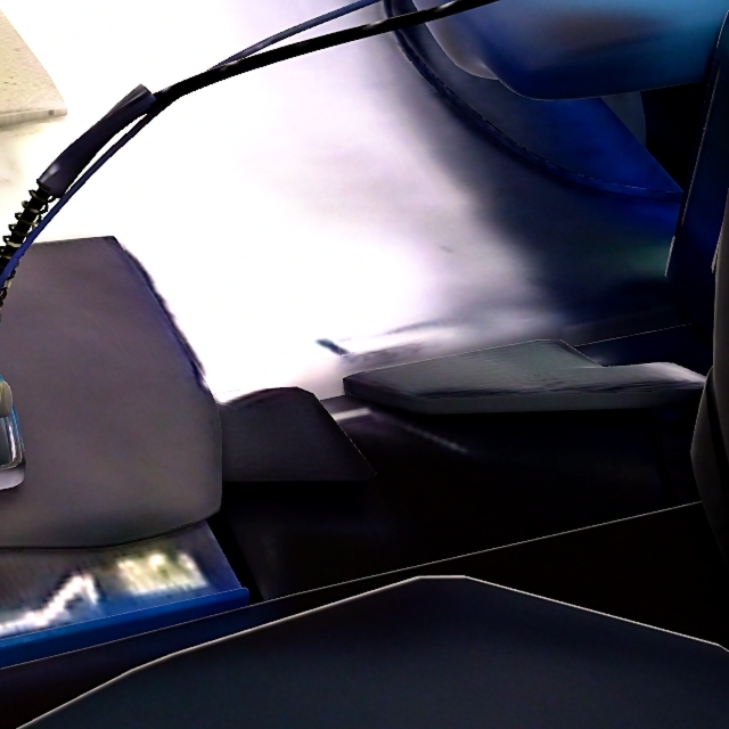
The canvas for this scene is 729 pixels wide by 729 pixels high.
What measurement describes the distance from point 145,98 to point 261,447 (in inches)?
10.35

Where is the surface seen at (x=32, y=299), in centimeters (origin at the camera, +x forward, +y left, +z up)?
(115.9, 20.3, 4.0)

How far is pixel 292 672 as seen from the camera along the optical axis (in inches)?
33.48

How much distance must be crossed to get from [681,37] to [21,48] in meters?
0.49

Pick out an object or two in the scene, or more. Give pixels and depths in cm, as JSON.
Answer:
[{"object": "grey cloth", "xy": [513, 367], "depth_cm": 114.6}, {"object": "dark flat panel", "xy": [294, 443], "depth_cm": 108.6}]

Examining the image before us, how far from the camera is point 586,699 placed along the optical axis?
85.0cm

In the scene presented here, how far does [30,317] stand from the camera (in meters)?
1.15

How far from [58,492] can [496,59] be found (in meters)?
0.36

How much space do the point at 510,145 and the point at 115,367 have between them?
365 mm

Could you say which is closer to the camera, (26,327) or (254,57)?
(254,57)

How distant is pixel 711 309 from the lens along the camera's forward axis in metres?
1.19

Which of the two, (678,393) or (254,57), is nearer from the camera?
(254,57)

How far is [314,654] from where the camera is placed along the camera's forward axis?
86.0cm

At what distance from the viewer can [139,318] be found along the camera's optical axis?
115.3 centimetres

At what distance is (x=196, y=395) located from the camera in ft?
3.62

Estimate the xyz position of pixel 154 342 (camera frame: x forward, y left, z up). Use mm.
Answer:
(1137, 126, 13)

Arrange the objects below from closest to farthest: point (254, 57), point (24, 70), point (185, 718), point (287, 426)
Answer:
point (185, 718)
point (254, 57)
point (287, 426)
point (24, 70)

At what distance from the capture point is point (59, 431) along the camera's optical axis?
3.507 ft
